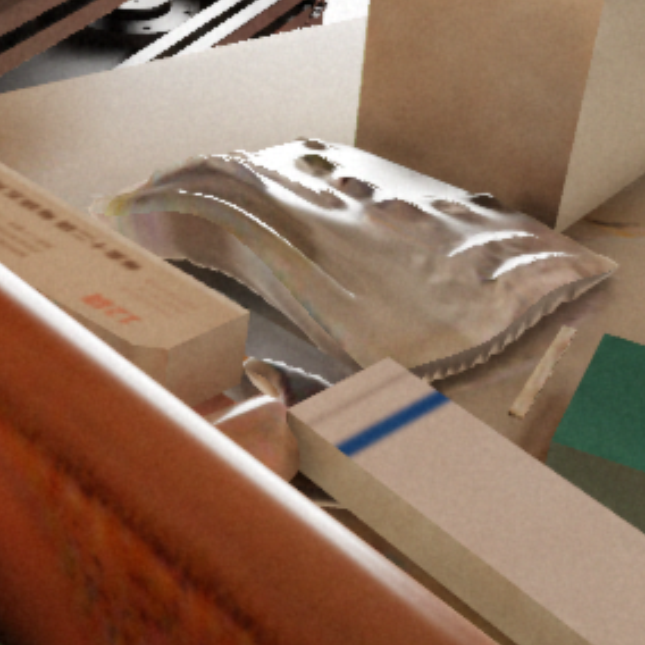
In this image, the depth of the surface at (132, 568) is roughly 0.148m.
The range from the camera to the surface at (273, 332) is 0.380m.
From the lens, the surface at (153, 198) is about 0.395m away.
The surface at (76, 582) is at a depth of 0.158m.
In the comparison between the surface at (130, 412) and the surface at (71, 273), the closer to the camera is the surface at (130, 412).
